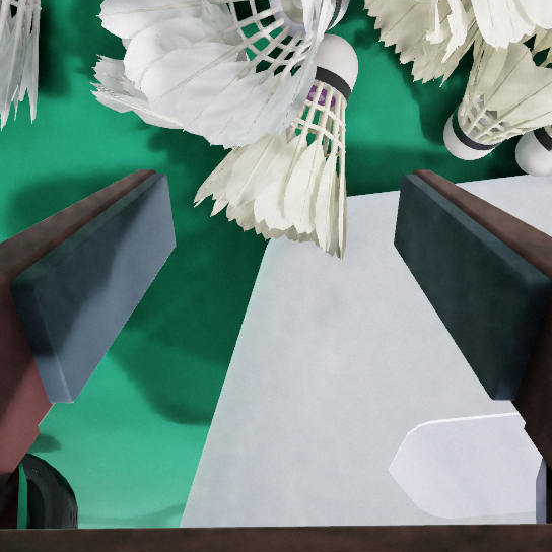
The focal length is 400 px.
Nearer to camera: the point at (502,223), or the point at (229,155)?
the point at (502,223)
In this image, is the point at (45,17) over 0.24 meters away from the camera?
no
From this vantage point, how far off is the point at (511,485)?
0.352 meters
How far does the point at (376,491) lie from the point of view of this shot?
0.100 meters
